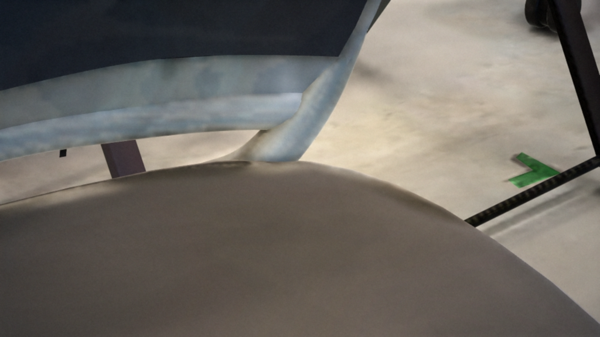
Input: please estimate depth for point column 520, row 189
(in feet) Return JSON.
Output: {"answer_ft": 7.6}
Input: the depth at point column 345, row 140 in feet? Return JSON.
Output: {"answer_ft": 8.0}
Input: Point column 309, row 247 vs point column 592, row 6: is the first one nearer the camera? Return JSON.
Output: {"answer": true}
